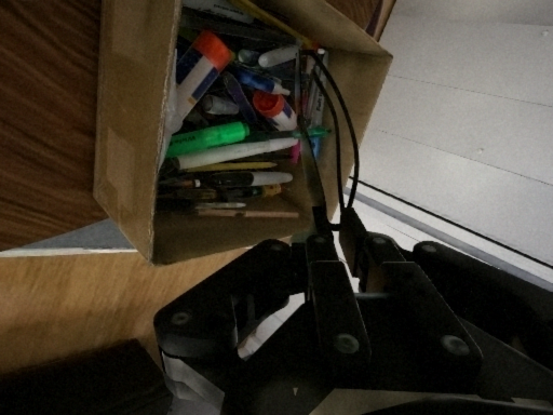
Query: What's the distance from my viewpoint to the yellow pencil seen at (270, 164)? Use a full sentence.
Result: The estimated depth of the yellow pencil seen at (270, 164) from the camera is 33.5cm.
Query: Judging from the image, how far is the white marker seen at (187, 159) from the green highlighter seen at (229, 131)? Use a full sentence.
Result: The straight-line distance between the white marker seen at (187, 159) and the green highlighter seen at (229, 131) is 4.5cm.
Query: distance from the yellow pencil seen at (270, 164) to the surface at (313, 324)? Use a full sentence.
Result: From the yellow pencil seen at (270, 164) to the surface at (313, 324) it is 26.4cm.
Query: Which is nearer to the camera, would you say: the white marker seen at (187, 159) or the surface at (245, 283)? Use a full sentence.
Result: Between the white marker seen at (187, 159) and the surface at (245, 283), the one more in the foreground is the surface at (245, 283).
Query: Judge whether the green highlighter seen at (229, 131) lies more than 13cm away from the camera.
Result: Yes
